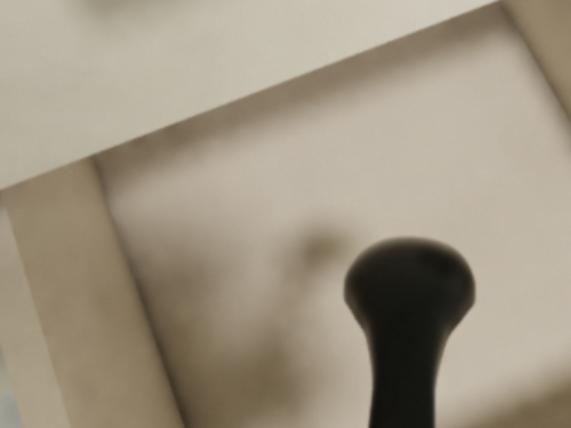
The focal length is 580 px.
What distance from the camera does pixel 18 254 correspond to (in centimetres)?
28.3

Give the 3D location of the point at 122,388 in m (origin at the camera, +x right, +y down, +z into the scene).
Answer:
(-0.082, 0.094, 0.316)

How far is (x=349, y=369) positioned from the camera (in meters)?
0.37

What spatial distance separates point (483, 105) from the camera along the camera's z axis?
1.394 feet

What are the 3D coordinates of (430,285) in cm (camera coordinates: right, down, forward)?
(4.6, 2.2, 17.4)

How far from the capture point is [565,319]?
1.158ft

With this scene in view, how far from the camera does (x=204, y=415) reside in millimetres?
375

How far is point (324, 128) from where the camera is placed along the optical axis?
44.0 centimetres

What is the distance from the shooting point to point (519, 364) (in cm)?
34.8

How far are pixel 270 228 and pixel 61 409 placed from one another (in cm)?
19.8

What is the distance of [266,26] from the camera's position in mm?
211

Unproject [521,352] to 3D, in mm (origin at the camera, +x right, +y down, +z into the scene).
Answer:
(156, 91, 351)

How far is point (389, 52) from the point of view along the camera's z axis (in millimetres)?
456
